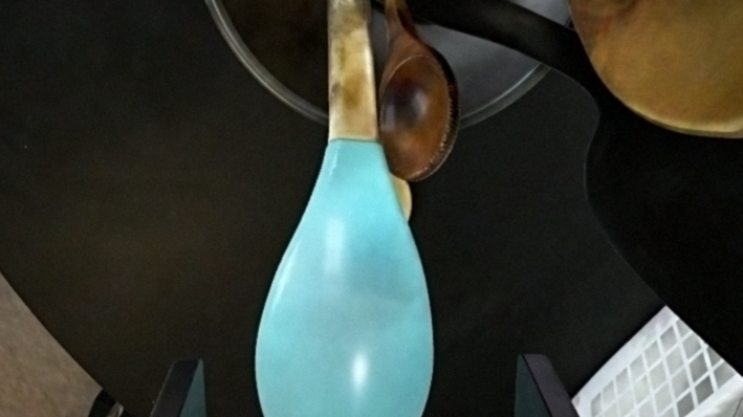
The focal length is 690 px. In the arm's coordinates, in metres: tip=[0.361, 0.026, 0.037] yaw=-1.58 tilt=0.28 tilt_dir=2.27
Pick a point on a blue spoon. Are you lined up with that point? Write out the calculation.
Blue spoon: at (364, 405)
Where the gripper would land: (380, 295)
Offset right in the picture ≈ -0.002 m
Offset up in the picture ≈ -0.029 m
Picture right, in the arm's axes = (cos(yaw), sin(yaw)) = (cos(-1.58), sin(-1.58)) = (-0.009, -1.000)
Picture up, in the arm's axes = (-sin(yaw), cos(yaw)) = (1.000, -0.009)
Move = offset right * picture right + offset up * picture up = -0.002 * (-0.009, -1.000) + (-0.029) * (1.000, -0.009) = (-0.029, 0.002) m
New position = tip + move = (0.361, 0.026) + (-0.029, 0.002) = (0.332, 0.028) m
Length of the move = sqrt((-0.029)^2 + 0.002^2) = 0.029 m
Lined up (within 0.02 m)? 0.029 >= 0.02, so no
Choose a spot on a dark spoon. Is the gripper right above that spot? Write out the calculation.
Dark spoon: at (412, 114)
Where the gripper would land: (380, 295)
Offset right in the picture ≈ 0.000 m
Offset up in the picture ≈ 0.034 m
Picture right, in the arm's axes = (cos(yaw), sin(yaw)) = (cos(-1.58), sin(-1.58)) = (-0.009, -1.000)
Picture up, in the arm's axes = (-sin(yaw), cos(yaw)) = (1.000, -0.009)
Move = offset right * picture right + offset up * picture up = 0.000 * (-0.009, -1.000) + 0.034 * (1.000, -0.009) = (0.034, 0.000) m
New position = tip + move = (0.361, 0.026) + (0.034, 0.000) = (0.395, 0.026) m
Length of the move = sqrt(0.034^2 + 0.000^2) = 0.034 m
Lined up (within 0.02 m)? 0.034 >= 0.02, so no
